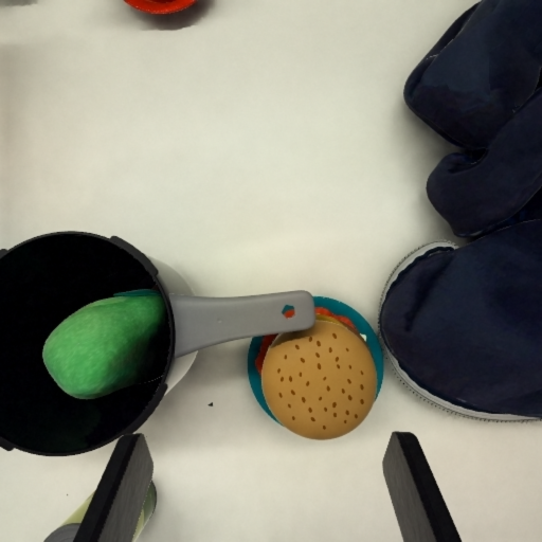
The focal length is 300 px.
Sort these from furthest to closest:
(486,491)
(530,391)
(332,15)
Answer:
(332,15) → (486,491) → (530,391)

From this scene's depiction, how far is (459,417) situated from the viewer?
224mm

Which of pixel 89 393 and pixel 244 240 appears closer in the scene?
pixel 89 393

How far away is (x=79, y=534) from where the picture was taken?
0.230 ft

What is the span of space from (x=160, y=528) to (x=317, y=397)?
0.571ft

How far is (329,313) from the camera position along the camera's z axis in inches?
8.54

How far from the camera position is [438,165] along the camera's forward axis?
0.743 feet

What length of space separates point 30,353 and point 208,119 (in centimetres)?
21.8

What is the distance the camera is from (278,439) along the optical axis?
228mm

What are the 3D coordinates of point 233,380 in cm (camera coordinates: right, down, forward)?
(-2.9, 8.5, 23.4)

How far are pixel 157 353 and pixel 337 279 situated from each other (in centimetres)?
15.1

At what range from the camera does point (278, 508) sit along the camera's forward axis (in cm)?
22.3

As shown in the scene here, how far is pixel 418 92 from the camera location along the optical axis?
8.30 inches

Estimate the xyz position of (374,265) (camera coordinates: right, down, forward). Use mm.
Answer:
(81, -5, 238)

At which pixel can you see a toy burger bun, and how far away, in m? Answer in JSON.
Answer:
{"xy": [317, 402], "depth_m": 0.164}

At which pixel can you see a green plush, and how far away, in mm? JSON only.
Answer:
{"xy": [106, 335], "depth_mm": 181}

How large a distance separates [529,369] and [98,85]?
0.396 metres

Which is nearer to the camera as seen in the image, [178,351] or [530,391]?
[178,351]

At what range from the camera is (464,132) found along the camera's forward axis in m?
0.196
